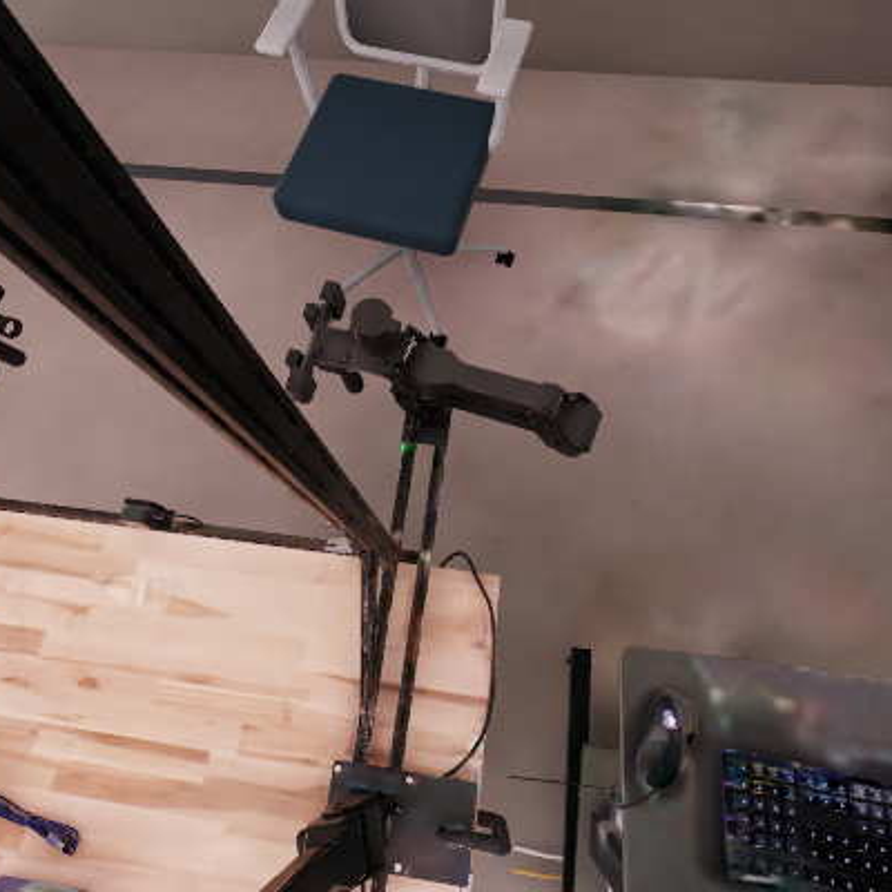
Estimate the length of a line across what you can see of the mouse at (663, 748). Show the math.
Real size ~ 12.1 cm
Edge pixels: (651, 787), (681, 696)
Apparent size = sqrt((681 - 651)**2 + (787 - 696)**2) = 96 px
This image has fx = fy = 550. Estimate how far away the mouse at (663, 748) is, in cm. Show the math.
Depth = focal length * real size / apparent size = 550 * 12.1 / 96 = 69.3 cm
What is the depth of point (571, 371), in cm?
192.0
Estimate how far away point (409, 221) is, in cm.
147.1
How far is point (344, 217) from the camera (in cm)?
150.5
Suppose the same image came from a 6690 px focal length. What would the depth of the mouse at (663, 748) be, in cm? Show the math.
Depth = focal length * real size / apparent size = 6690 * 12.1 / 96 = 843.2 cm
